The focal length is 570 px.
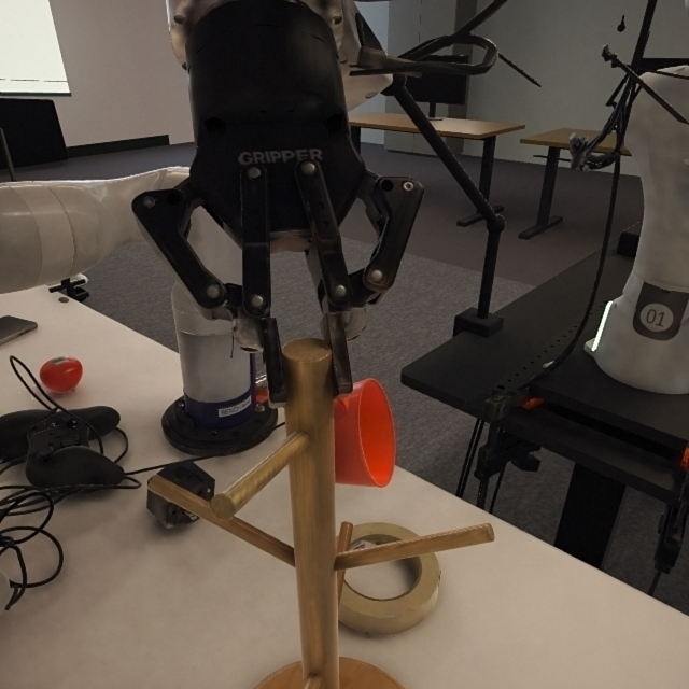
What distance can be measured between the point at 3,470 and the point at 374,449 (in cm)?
57.7

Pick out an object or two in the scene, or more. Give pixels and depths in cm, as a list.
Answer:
- smartphone [15, 326]: 107.4 cm
- red tomato [65, 367]: 86.5 cm

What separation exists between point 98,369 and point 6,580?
46.6cm

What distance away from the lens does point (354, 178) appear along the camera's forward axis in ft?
0.885

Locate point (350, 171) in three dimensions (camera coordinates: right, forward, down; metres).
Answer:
(0.003, 0.270, -0.081)

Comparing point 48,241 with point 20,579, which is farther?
point 20,579

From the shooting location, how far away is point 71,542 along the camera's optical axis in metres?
0.622

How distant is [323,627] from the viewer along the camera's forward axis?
12.71 inches

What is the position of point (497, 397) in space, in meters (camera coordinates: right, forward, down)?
(0.200, 0.750, 0.070)

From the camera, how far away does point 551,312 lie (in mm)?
1103

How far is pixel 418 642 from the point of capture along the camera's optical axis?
0.519 meters

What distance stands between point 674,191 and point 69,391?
889 mm

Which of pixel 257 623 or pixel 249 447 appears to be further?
pixel 249 447

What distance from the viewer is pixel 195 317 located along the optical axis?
69.3 centimetres

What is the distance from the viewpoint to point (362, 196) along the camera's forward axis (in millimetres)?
281

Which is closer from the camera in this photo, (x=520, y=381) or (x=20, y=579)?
(x=20, y=579)

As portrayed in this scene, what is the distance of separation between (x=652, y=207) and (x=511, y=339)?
0.339 metres

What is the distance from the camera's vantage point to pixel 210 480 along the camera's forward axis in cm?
64.5
